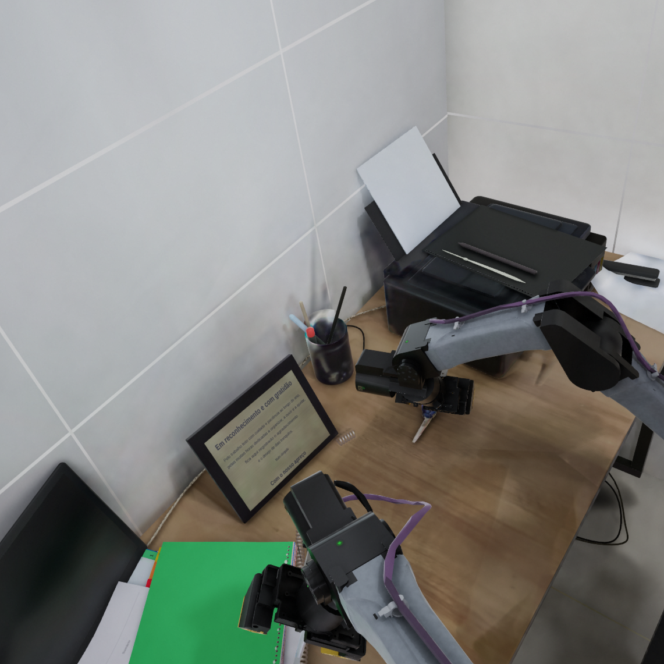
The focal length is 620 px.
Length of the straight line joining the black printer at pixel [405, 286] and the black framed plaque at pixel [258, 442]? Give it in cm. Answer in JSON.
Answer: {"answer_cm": 42.7}
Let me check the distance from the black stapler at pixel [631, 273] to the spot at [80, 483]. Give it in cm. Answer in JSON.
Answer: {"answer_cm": 114.2}
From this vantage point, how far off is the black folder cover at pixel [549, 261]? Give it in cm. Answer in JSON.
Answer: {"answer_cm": 121.8}
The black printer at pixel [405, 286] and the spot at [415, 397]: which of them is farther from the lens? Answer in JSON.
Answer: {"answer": "black printer at pixel [405, 286]"}
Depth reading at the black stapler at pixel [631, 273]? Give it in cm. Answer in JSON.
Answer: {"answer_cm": 132.9}
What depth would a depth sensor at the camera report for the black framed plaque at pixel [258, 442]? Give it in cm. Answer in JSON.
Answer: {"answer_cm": 106.7}
